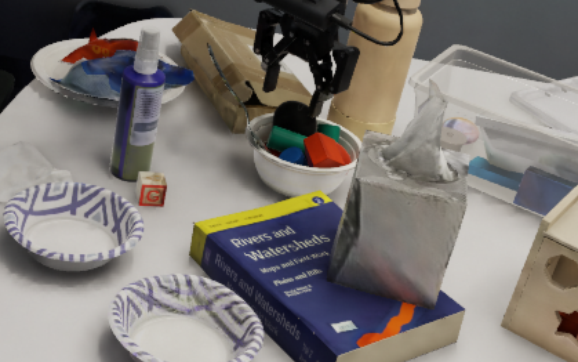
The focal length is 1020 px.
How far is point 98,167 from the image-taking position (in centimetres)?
125.6

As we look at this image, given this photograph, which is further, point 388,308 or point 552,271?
point 552,271

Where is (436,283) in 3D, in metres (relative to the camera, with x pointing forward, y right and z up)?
(1.048, 0.149, -0.104)

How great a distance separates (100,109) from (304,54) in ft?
1.01

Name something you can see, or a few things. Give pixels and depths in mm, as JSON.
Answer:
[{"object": "blue textbook", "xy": [258, 265], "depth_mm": 1066}, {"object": "silver tissue box", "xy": [422, 225], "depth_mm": 1019}, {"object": "patterned paper bowl", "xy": [204, 311], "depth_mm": 1036}, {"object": "purple spray bottle", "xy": [140, 107], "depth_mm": 1189}]

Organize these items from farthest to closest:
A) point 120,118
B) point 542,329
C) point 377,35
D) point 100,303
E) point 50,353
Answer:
point 377,35 > point 120,118 > point 542,329 > point 100,303 > point 50,353

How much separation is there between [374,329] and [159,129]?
0.49 meters

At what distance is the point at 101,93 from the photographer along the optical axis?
1358 mm

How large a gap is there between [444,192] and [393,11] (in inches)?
15.97

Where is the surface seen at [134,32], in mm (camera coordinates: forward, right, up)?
(1643, -250, 241)

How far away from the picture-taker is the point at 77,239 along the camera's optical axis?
1.11 m

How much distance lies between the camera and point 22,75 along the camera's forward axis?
304.8cm

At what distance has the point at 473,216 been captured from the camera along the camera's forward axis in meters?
1.35

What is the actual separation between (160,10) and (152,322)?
78.44 inches

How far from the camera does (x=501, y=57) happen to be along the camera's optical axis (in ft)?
9.77

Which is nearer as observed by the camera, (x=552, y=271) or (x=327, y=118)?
(x=552, y=271)

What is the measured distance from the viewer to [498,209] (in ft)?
4.53

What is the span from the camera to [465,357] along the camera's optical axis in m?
1.08
